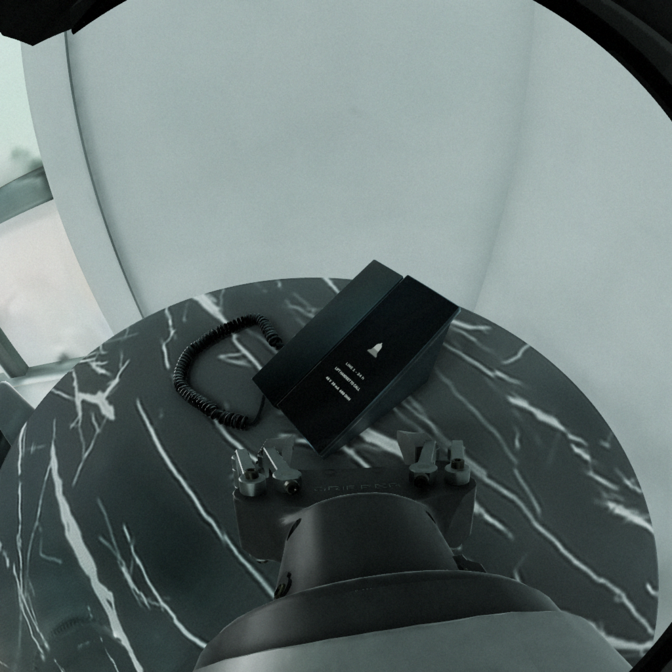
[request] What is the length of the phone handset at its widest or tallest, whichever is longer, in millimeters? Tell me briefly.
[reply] It's about 190 mm long.
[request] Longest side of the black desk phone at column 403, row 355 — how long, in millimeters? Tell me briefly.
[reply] Around 191 mm long.
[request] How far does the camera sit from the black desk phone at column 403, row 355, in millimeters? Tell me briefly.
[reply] That's 297 mm.
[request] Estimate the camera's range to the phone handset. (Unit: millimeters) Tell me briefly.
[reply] 333 mm from the camera.
